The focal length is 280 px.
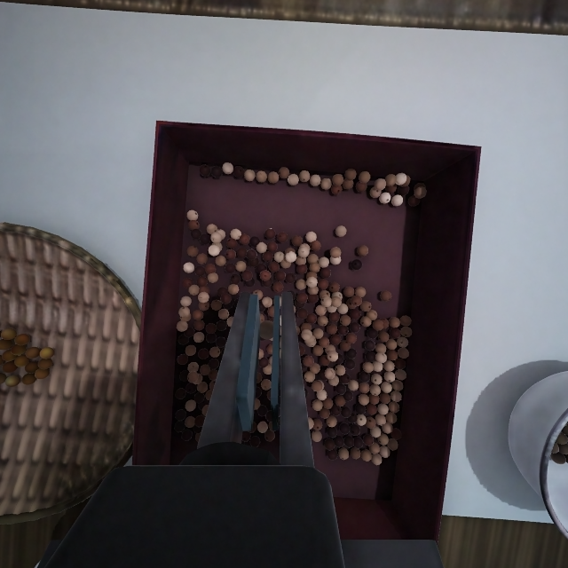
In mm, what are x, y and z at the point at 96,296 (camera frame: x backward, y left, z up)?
(-198, 134, -9)

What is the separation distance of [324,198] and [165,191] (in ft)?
0.351

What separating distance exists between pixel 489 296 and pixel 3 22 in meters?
0.399

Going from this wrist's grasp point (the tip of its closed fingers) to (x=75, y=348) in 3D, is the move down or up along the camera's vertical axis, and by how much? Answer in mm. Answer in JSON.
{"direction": "down", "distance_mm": 36}

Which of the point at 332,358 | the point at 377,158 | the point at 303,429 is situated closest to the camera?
the point at 303,429

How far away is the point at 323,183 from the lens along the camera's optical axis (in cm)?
19.4

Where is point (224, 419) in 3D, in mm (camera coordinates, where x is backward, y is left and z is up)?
(-69, 15, -34)

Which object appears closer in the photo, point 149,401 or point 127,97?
point 149,401

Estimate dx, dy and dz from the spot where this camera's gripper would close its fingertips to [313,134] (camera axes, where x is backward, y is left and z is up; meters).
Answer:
(-0.035, -0.023, 0.093)

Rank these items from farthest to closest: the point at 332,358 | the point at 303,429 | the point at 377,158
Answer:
the point at 332,358 > the point at 377,158 > the point at 303,429

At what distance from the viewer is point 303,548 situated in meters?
0.021

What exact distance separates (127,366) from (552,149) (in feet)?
1.135

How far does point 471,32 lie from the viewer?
7.70 inches

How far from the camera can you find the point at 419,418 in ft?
0.614

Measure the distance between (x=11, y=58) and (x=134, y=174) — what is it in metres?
0.114

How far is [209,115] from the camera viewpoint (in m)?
0.201

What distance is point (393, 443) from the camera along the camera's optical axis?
0.206 m

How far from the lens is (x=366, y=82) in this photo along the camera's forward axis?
199 mm

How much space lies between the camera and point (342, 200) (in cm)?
20.2

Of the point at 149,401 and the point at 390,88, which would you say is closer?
the point at 149,401

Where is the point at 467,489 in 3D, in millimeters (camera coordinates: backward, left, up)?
(-216, -143, -161)

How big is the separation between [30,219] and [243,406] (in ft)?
0.752

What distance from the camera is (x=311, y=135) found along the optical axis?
150mm

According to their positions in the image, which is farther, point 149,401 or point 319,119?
point 319,119

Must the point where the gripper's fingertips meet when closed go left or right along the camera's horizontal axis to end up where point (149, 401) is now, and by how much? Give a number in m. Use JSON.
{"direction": "left", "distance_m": 0.077}

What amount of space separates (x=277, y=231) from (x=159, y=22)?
169mm

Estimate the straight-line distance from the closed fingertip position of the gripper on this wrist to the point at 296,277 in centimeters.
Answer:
9.4
